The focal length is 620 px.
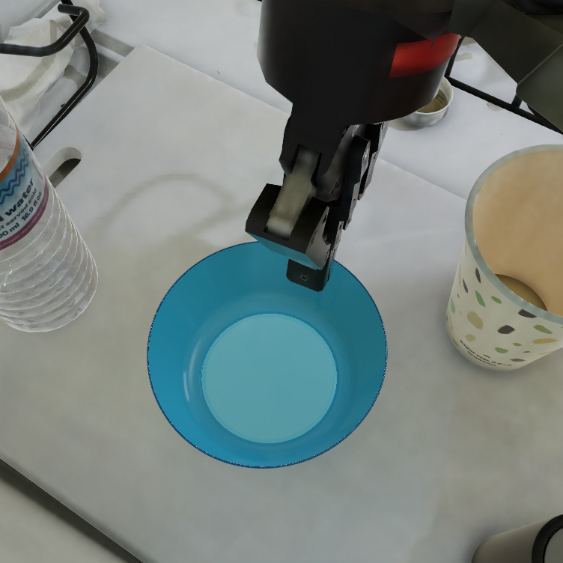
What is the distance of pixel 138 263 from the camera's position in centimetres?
39.2

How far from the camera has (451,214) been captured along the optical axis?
1.337 feet

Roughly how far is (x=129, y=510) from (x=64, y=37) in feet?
1.042

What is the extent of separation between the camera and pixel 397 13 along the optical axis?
0.198 meters

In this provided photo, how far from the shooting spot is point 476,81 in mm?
510

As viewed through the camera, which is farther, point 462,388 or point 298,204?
point 462,388

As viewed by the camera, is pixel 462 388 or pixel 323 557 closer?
pixel 323 557

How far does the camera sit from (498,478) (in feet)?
1.095

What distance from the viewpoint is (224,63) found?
485 millimetres

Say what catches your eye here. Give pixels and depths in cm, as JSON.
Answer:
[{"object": "blue bowl", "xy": [300, 359], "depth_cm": 35.4}]

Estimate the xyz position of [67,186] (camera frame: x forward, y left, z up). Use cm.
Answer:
(41.8, 14.3, 6.4)

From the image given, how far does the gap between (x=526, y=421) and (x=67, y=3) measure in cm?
42.5

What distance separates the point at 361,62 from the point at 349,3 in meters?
0.019

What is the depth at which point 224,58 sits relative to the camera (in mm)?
487

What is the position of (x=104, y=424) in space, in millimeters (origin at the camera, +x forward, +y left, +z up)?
(347, 98, -79)

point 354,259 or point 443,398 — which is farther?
point 354,259

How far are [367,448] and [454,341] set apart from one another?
81mm

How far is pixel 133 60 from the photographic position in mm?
468
